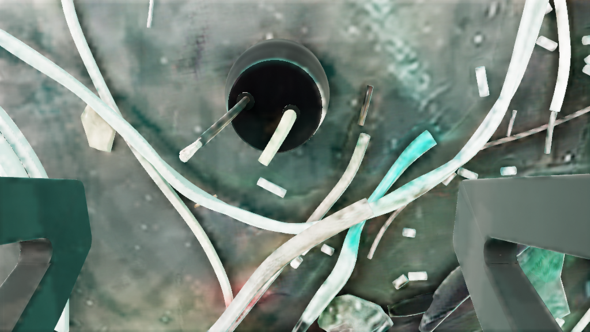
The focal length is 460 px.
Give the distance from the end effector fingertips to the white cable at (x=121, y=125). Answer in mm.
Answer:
114 millimetres
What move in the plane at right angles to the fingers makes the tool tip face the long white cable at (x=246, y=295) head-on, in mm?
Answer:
left: 16 millimetres, down: 74 millimetres
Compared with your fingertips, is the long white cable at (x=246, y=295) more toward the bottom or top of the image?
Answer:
bottom
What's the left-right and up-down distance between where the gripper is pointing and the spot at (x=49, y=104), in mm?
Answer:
left: 100 millimetres, up: 1 millimetre
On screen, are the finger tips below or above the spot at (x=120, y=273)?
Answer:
above
